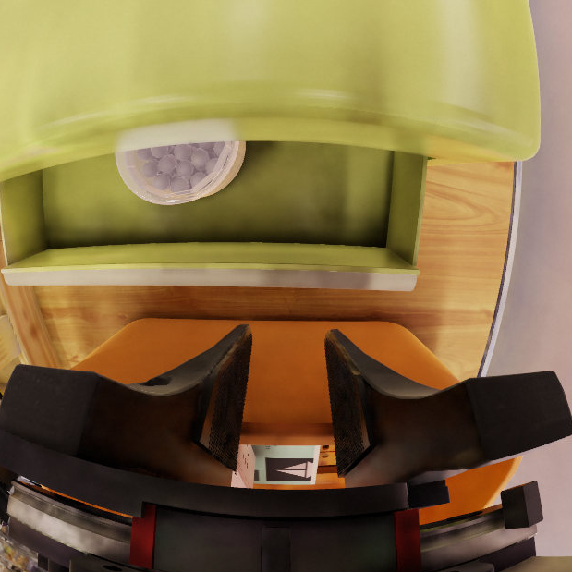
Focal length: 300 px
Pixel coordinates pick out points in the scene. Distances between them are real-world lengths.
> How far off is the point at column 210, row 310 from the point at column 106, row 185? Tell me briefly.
6.2 inches
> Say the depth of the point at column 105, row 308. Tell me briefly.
About 11.4 inches from the camera.
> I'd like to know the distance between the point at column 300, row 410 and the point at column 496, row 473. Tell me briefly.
About 6.7 inches apart.
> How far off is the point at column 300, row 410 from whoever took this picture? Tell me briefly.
Looks like 5.9 inches.
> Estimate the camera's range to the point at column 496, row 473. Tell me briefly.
Roughly 6.2 inches.
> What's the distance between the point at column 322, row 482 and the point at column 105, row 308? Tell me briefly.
Roughly 13.5 inches in a straight line.
